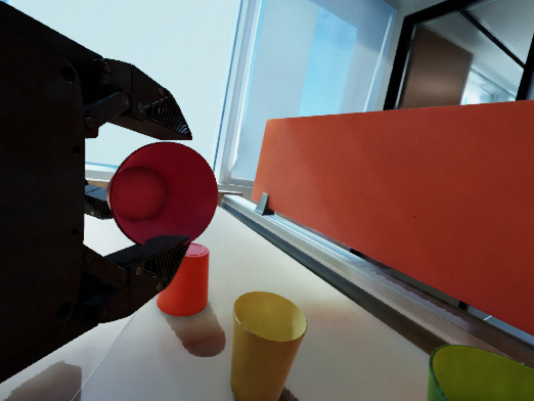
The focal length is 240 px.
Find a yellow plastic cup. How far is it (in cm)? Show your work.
Location: (265, 361)
Edge pixels: (231, 349), (297, 352)
Size in pixels = sqrt((297 - 231)^2 + (352 - 349)^2) = 66 px
Actual size ≈ 6.3 cm
Depth = focal length * actual size / size in pixels = 240 * 6.3 / 66 = 22.9 cm
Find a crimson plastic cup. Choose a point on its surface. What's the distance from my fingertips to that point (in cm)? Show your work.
Where the fingertips would meet: at (182, 194), depth ≈ 19.7 cm
Crimson plastic cup: at (149, 210), depth ≈ 23.2 cm
Forward = object depth - fingertip depth = 23.2 - 19.7 = 3.5 cm
Right of the fingertips ≈ -4.3 cm
Down from the fingertips ≈ 1.7 cm
Distance = sqrt(forward^2 + right^2 + down^2) = sqrt(3.5^2 + (-4.3)^2 + 1.7^2) = 5.8 cm
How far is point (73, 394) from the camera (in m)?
0.209
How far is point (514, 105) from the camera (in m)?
0.338
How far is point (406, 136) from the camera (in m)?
0.456
